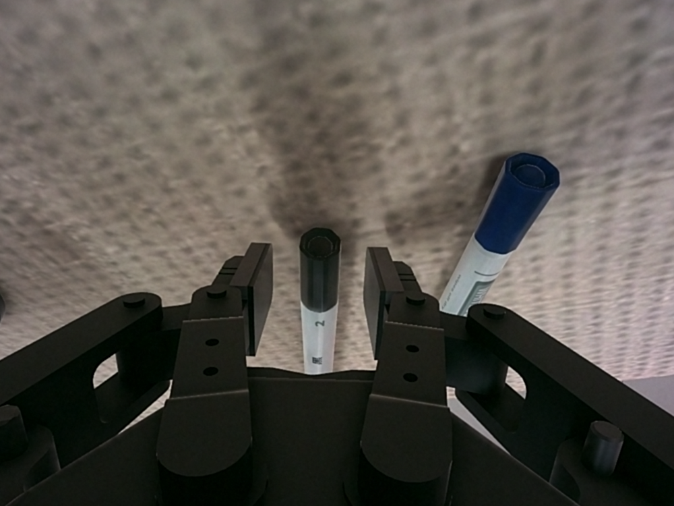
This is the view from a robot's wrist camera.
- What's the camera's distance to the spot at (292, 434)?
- 7.3 cm
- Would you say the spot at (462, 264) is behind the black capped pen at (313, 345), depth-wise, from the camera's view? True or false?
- false
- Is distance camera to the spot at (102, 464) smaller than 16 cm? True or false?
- true
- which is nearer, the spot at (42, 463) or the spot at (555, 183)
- the spot at (42, 463)
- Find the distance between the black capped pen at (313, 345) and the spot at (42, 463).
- 13.8 cm
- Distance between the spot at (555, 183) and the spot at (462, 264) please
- 4.8 cm
